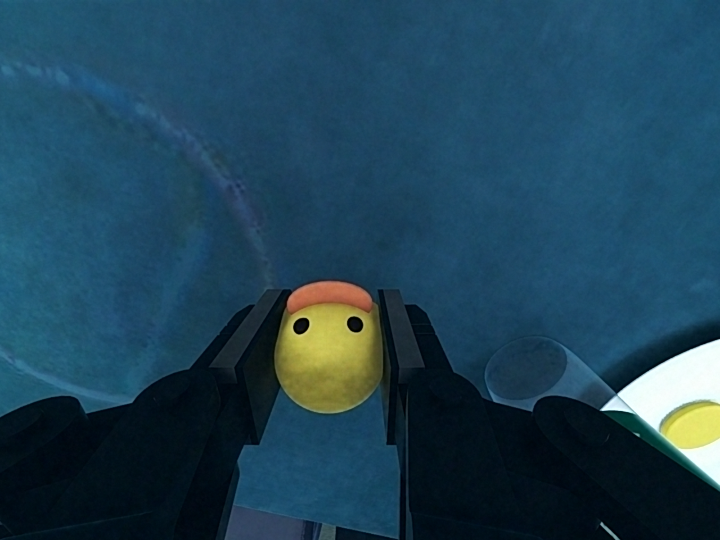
<question>What's the depth to the point at (275, 379), in inches? Just the number.</question>
<answer>2.8</answer>
<question>Between the point at (665, 94) and the small yellow toy at (314, 339), which is at greater depth?</question>
<answer>point at (665, 94)</answer>
<question>Does the point at (491, 203) sit beyond the 10 inches mark from the camera? (Y/N)</question>
<answer>N</answer>
<question>In terms of depth, which comes first from the camera: the point at (372, 518) or the point at (208, 170)?</question>
<answer>point at (208, 170)</answer>
<question>How far apart are the small yellow toy at (314, 339) and the point at (665, 94) in real space, point to point, in inches? Just the number.</question>
<answer>8.2</answer>
<question>the point at (615, 30) further than 12 inches from cam
(Y/N)</question>
<answer>N</answer>
